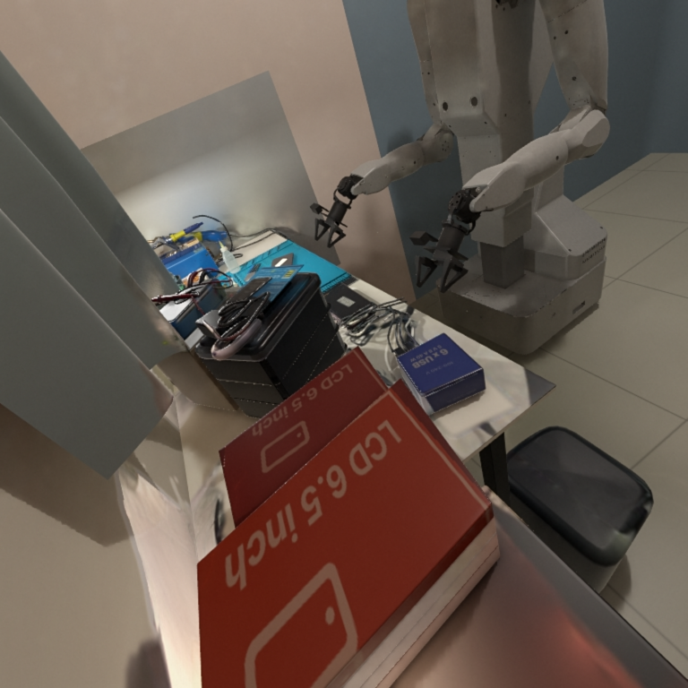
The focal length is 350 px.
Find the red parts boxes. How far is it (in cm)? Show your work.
Position in the image: (321, 553)
Edges: (199, 647), (455, 454)
Apparent size = √((455 - 199)² + (647 - 454)²) = 321 px
True size ≈ 26.5 cm
Depth = focal length × true size / apparent size = 350 × 26.5 / 321 = 28.9 cm
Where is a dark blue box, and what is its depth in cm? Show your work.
Position in the image: (430, 378)
Edges: (428, 339), (456, 403)
Apparent size = √((456 - 428)² + (403 - 339)²) = 70 px
True size ≈ 11.1 cm
Depth = focal length × true size / apparent size = 350 × 11.1 / 70 = 55.5 cm
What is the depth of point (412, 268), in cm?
191.7
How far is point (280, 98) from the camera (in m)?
1.299
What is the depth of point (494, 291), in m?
1.466
